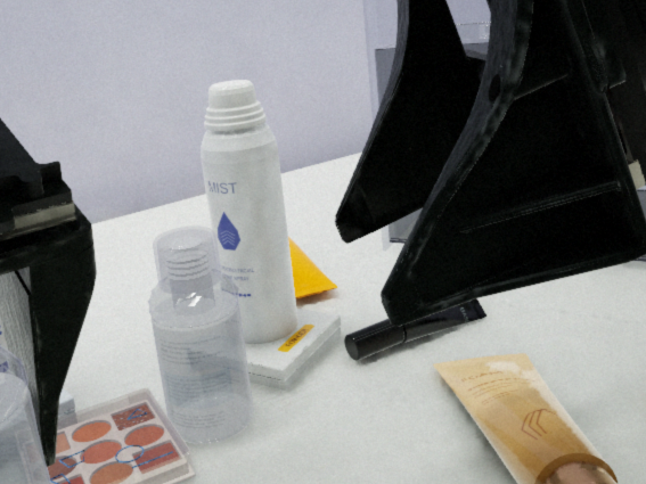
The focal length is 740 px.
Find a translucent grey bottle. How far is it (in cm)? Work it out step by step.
Location: (193, 359)
Opposite edges: (159, 368), (245, 353)
Size in pixels = sqrt((245 - 159)**2 + (368 - 353)**2) = 87 px
Real size ~ 4.4 cm
Depth = focal length * real size / size in pixels = 740 * 4.4 / 87 = 37.4 cm
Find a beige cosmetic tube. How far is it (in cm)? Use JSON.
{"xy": [546, 434], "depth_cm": 29.9}
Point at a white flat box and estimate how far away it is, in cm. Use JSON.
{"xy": [279, 369], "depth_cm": 41.7}
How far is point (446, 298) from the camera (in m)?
0.23
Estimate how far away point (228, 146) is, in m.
0.41
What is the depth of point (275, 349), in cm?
42.8
